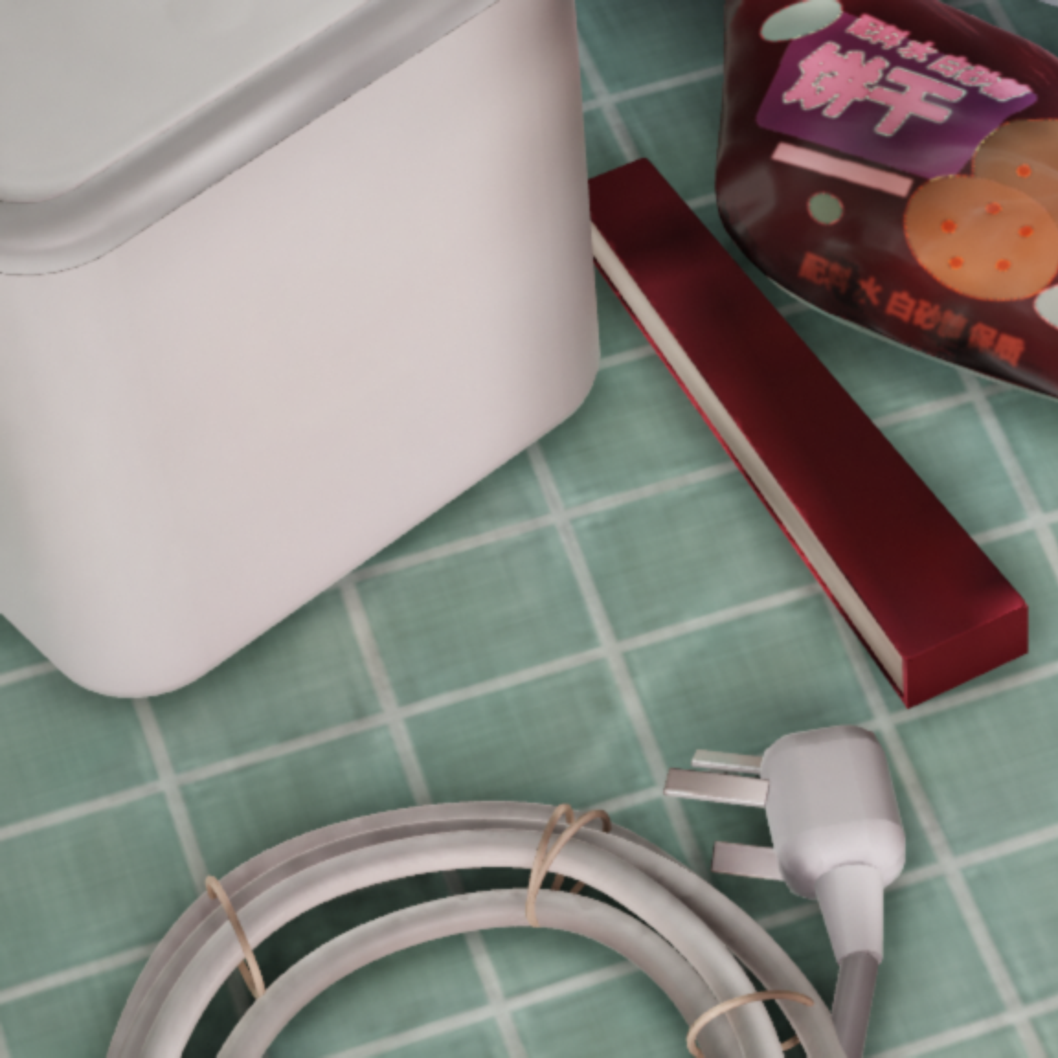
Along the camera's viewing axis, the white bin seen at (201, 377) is 894mm out.
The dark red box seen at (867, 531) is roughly 30mm across.
